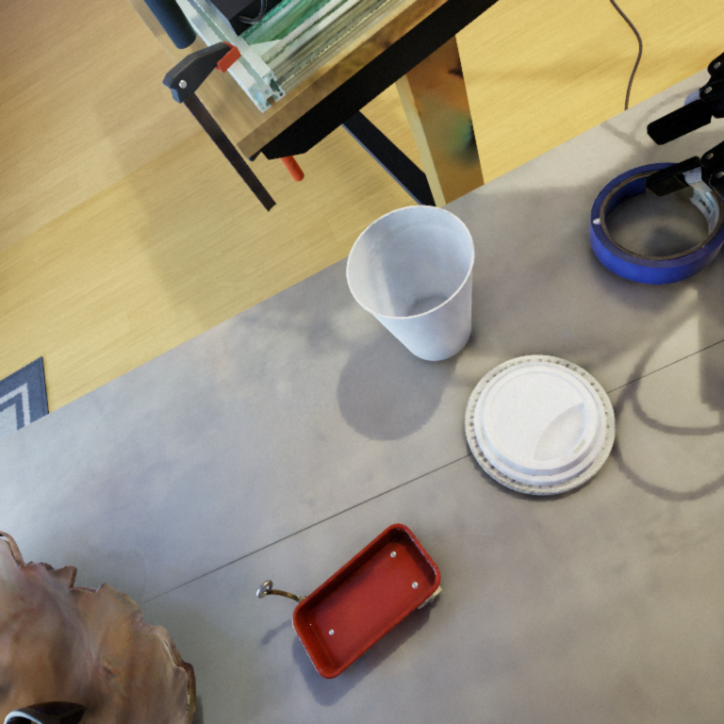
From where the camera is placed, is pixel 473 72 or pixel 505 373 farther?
pixel 473 72

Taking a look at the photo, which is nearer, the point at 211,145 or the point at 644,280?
the point at 644,280

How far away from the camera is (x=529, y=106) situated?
143.9 centimetres

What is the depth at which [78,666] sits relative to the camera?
413 millimetres

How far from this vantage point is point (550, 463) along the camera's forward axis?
1.134 feet

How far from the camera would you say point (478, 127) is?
1.468 m

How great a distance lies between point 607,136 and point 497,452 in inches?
11.92

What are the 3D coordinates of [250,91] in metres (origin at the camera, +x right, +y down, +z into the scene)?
(-0.138, -0.334, 0.638)

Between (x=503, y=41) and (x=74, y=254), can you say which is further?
(x=74, y=254)

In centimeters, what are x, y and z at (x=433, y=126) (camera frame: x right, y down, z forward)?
(11.6, -38.2, 83.8)

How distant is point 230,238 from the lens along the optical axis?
1.617m

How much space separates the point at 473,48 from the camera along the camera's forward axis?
158.7 cm

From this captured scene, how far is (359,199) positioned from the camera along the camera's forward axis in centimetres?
150.9

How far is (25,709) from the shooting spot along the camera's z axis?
375 mm

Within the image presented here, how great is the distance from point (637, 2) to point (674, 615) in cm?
173.3

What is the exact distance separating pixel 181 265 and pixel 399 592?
150.0 centimetres

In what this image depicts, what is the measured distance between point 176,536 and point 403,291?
0.934ft
